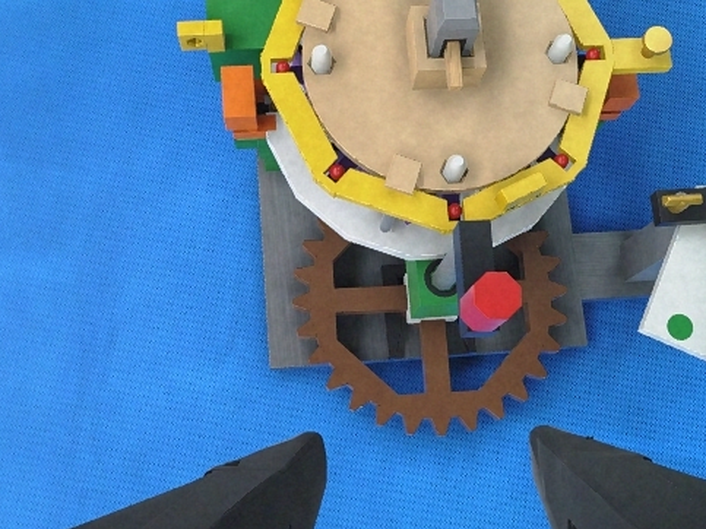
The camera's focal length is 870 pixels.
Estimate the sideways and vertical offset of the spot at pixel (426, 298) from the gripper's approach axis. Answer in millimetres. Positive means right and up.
6, -71
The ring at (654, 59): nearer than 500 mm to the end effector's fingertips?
Yes
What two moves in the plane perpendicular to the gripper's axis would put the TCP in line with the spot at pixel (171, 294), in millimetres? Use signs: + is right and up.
-124, -94
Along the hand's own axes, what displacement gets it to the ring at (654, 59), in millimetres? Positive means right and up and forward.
100, 29, 250
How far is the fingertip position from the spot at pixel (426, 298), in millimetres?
229
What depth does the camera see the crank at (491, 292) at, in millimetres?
286
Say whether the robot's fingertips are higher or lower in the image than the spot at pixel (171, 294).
Lower
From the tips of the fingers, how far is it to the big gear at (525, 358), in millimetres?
274
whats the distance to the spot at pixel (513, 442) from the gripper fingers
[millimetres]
294
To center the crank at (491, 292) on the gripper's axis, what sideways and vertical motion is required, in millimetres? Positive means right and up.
24, -26
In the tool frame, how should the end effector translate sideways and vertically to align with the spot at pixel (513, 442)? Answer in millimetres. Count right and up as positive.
54, -161
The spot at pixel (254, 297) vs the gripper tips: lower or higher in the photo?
Higher
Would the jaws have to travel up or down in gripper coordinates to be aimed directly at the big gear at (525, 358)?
down
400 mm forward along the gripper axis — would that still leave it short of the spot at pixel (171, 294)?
No
